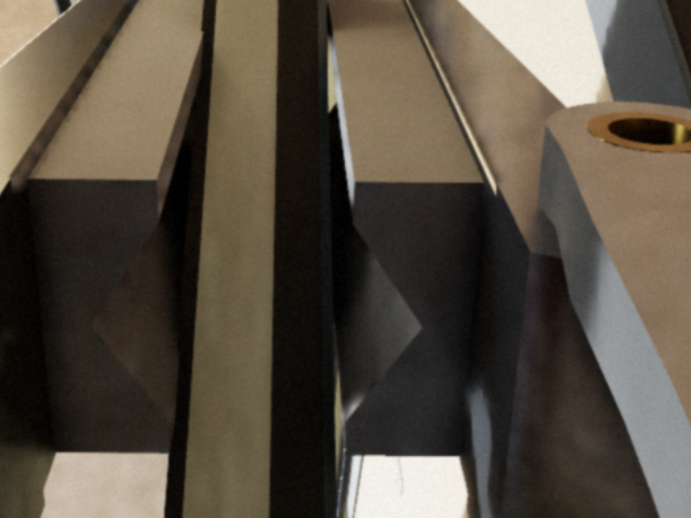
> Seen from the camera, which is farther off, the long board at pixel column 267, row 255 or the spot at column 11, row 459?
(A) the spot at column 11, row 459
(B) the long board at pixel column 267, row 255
B
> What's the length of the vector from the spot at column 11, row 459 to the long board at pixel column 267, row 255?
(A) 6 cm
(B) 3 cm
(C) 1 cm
B
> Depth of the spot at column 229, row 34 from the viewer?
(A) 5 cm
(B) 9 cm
B
